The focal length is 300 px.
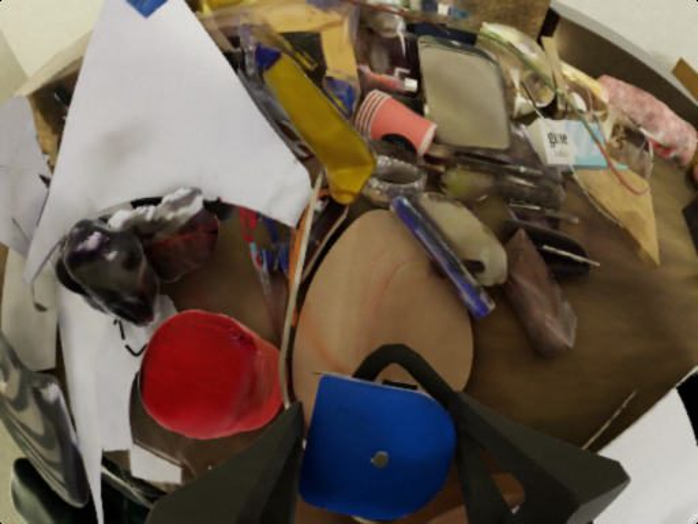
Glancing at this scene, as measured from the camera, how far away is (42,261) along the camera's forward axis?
19.0 centimetres

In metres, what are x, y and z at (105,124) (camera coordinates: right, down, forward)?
(-0.223, -0.126, 0.190)

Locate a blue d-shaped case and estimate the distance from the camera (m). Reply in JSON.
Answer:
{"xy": [349, 449], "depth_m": 0.099}

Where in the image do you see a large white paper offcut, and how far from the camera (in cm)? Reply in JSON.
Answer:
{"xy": [137, 96], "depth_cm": 18.9}

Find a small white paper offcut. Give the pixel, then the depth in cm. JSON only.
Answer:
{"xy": [169, 475], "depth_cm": 17.4}

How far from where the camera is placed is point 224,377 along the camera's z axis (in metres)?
0.138

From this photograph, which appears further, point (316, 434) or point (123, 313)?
point (123, 313)

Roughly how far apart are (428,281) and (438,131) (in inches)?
6.87

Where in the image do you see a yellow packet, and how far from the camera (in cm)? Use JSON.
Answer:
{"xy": [345, 176], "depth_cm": 22.1}

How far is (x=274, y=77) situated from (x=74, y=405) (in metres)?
0.366

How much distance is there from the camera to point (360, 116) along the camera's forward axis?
269 millimetres

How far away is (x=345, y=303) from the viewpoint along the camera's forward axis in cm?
22.8

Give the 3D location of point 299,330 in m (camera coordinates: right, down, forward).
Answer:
(-0.037, 0.051, 0.218)

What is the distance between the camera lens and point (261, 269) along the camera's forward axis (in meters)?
0.255

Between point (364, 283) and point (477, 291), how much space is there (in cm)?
9.0

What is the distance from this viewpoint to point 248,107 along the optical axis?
0.711 feet

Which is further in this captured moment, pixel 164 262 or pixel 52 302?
pixel 52 302

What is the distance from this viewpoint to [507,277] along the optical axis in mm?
238

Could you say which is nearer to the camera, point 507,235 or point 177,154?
point 177,154

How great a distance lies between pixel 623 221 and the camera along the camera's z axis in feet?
0.889

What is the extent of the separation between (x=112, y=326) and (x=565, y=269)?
0.452 metres
